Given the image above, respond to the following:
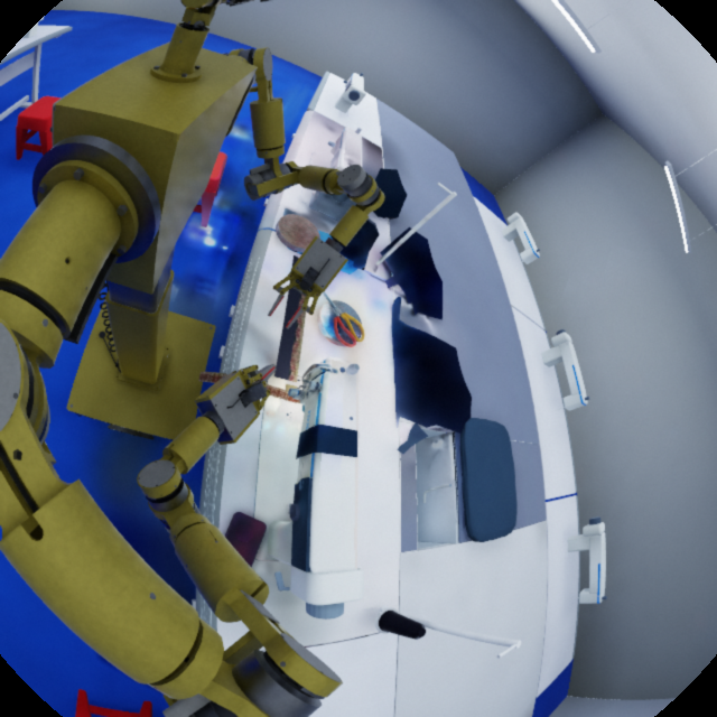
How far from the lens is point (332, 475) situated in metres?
0.56

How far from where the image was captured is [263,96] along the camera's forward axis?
0.55 metres

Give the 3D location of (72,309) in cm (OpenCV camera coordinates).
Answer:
(-24.7, -4.2, 19.7)

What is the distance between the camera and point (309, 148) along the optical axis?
1.32 meters

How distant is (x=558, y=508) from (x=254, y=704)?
1.83 meters

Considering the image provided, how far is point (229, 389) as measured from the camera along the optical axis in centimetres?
51.3

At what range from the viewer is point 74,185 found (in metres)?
0.18

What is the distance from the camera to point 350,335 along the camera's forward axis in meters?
0.96

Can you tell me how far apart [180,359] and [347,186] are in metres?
0.91

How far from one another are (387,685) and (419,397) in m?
0.95

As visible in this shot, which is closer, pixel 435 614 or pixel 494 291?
pixel 435 614

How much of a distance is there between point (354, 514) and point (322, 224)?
100.1 centimetres

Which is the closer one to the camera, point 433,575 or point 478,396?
point 433,575

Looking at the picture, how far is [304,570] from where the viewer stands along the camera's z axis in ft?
1.53

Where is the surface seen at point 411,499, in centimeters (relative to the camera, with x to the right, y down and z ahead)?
(16.2, 42.7, 90.0)

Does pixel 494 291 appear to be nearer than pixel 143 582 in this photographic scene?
No

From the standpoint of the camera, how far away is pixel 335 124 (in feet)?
5.20
